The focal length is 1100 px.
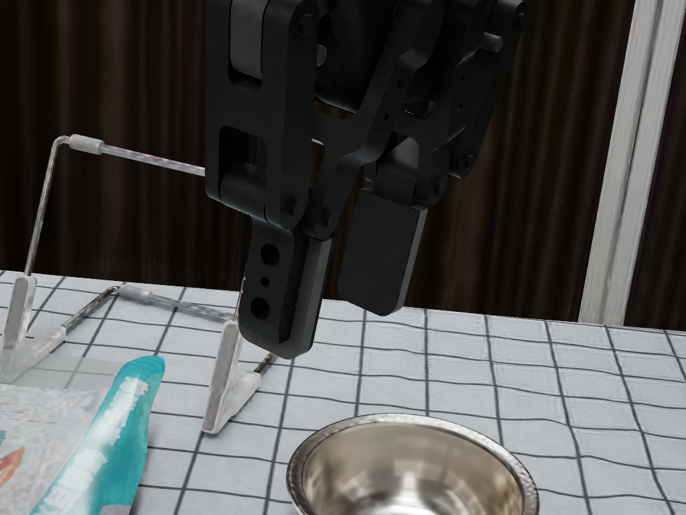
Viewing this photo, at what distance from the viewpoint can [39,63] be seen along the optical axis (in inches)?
46.11

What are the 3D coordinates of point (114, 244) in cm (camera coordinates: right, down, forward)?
(-27.6, -1.6, 133.0)

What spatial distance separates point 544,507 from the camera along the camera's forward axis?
0.649 meters

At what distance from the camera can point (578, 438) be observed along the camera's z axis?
2.349 feet

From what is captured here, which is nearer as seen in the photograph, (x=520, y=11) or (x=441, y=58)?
(x=441, y=58)

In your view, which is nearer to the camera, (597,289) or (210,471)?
(210,471)

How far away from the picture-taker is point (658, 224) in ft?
3.320

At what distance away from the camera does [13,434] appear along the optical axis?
586 mm

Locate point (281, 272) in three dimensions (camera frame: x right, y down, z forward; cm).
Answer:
(-1.7, 0.4, 29.5)

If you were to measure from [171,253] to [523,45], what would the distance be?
54.6 cm

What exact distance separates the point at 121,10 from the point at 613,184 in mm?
567

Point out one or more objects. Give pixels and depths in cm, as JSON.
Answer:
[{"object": "metal wire stand", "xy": [19, 313], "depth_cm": 70.8}]

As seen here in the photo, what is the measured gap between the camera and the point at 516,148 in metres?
1.114

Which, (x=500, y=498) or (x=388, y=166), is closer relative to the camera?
(x=388, y=166)

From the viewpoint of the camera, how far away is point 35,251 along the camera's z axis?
710 mm

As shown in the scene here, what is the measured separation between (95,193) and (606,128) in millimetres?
595

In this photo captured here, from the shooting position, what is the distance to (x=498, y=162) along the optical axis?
1145mm

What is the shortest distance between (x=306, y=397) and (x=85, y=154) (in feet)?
2.030
